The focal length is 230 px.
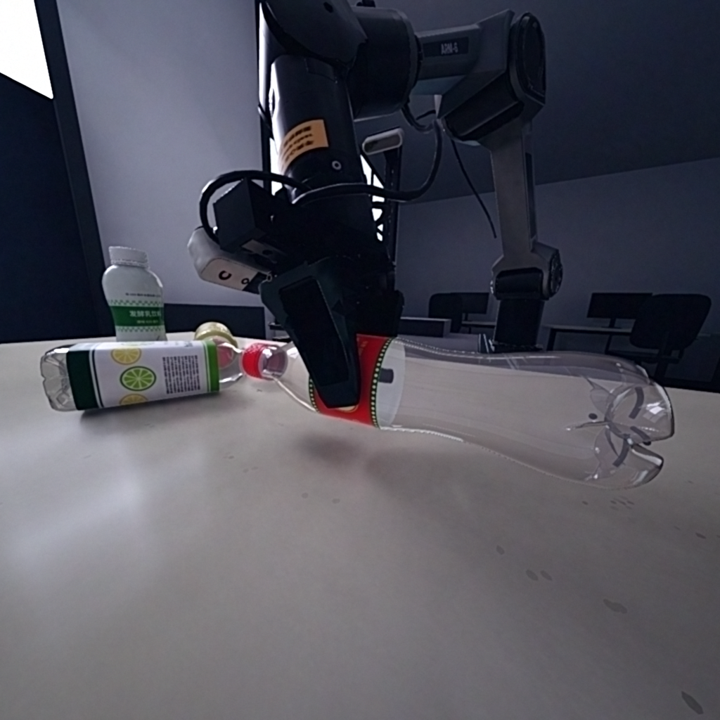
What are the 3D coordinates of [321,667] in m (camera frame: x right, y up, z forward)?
(-0.011, -0.088, 0.066)

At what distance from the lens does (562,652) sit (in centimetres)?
7.1

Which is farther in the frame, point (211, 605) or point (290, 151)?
point (290, 151)

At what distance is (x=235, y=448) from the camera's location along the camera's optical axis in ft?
0.546

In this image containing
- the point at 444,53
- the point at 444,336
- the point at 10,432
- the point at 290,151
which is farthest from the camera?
the point at 444,336

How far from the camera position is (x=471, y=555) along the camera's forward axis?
9.9 cm

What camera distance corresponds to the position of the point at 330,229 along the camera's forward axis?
11.1cm

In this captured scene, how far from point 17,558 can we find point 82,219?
4.590ft

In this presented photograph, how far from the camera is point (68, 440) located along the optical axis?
0.555 ft

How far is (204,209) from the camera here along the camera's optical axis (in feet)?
0.388

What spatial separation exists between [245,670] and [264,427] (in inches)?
5.69

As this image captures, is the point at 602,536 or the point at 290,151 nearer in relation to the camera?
the point at 602,536

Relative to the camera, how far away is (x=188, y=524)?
0.354 ft

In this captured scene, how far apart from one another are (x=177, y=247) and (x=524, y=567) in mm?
1678

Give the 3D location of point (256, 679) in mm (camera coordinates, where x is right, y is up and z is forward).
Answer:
(-29, -88, 64)

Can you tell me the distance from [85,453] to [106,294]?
0.275 m

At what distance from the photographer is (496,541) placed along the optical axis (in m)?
0.106
